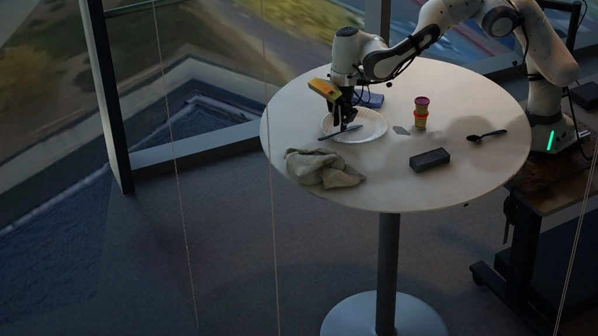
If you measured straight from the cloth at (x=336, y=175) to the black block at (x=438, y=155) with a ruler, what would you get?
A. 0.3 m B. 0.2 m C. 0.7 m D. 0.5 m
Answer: A
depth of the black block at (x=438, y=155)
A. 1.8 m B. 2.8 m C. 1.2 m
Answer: B
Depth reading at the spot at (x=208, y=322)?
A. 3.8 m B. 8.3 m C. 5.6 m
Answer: A
